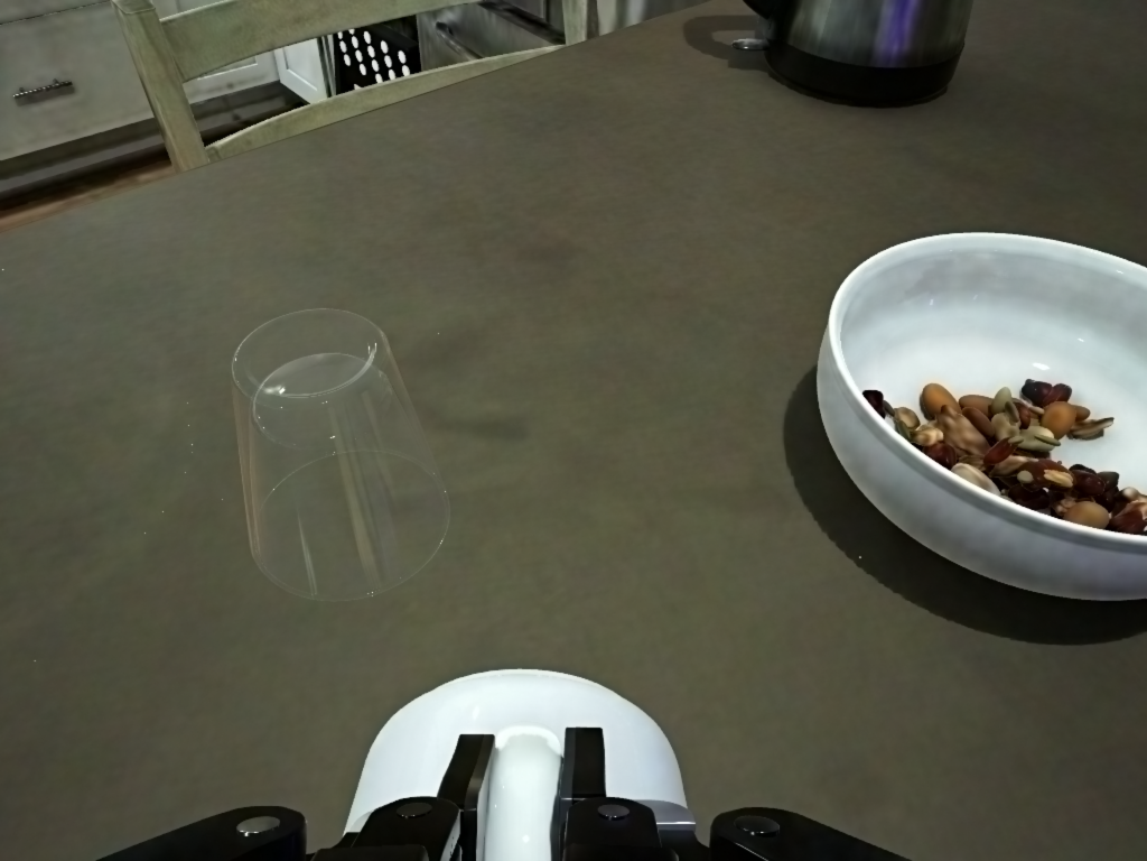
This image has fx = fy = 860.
I'm wondering whether the clear cup @ column 351, row 447 is less wide than 13 centimetres.
Answer:
Yes.
Give the true size of the clear cup @ column 351, row 447 along its longest axis. (Unit: cm)
Answer:
10.2
From the camera, how far is the clear cup @ column 351, row 447, in cm?
Answer:
27.1
